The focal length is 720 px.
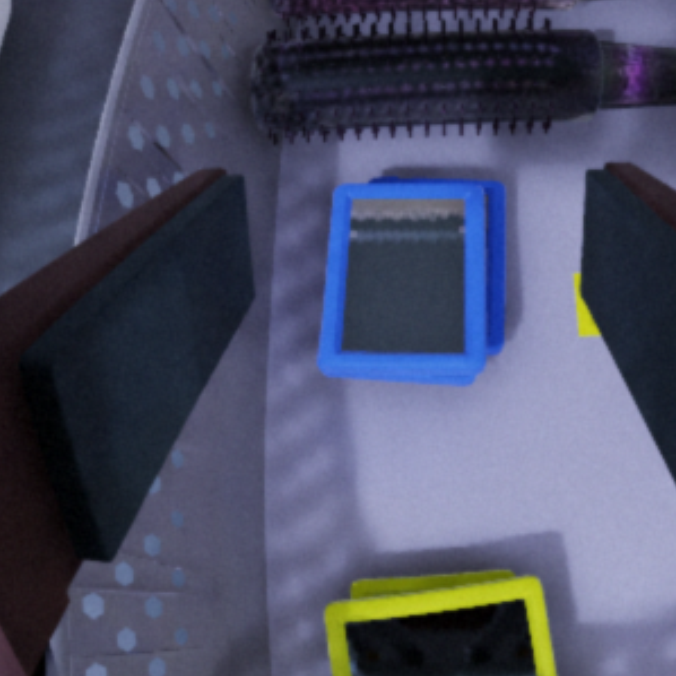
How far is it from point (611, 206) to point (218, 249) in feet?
0.16

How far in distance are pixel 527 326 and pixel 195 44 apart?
125 mm

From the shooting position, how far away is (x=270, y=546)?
0.616 ft

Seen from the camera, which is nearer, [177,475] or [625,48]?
[177,475]

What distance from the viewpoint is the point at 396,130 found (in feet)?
0.73

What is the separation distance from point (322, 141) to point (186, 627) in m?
0.15

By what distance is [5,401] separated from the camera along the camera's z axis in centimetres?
4.8

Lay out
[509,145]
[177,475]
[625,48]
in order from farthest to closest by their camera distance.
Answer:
1. [509,145]
2. [625,48]
3. [177,475]

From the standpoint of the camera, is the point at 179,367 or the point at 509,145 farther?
the point at 509,145

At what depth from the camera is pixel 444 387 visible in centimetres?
19.5

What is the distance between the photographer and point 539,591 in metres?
0.16

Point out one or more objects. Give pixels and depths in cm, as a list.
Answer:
- small blue framed mirror [378,270]: 18.7 cm
- small yellow framed mirror [480,645]: 16.0 cm

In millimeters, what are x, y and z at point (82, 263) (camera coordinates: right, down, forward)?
(-24, -7, 65)

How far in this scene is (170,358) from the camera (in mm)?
73

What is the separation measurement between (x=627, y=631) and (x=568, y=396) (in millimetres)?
66

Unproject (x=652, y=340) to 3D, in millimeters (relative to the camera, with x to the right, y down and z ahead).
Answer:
(31, 1, 68)

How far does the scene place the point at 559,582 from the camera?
0.17 metres

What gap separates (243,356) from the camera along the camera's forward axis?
20.1 centimetres
